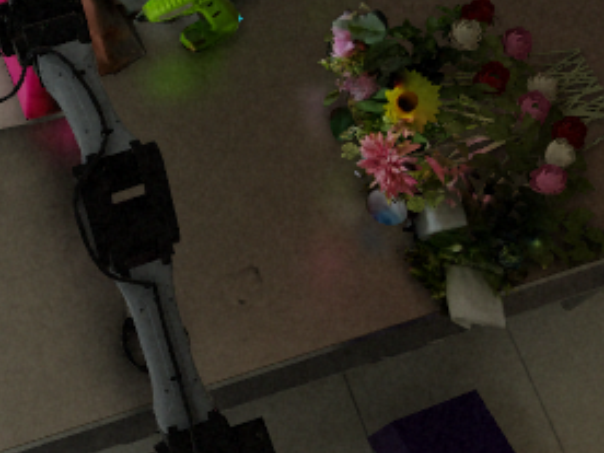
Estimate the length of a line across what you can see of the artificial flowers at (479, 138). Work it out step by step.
Physical size ≈ 40.9 cm
Edges: (406, 19), (553, 260)
Size in the image = √((553 − 406)² + (260 − 19)²) = 282 px
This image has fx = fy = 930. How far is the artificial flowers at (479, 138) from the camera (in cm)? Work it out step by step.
Depth = focal length × physical size / size in the image = 930 × 40.9 / 282 = 134.9 cm
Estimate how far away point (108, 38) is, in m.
1.401
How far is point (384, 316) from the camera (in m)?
1.274
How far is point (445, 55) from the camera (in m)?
1.351
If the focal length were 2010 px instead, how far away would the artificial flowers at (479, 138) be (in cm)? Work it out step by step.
Depth = focal length × physical size / size in the image = 2010 × 40.9 / 282 = 291.5 cm
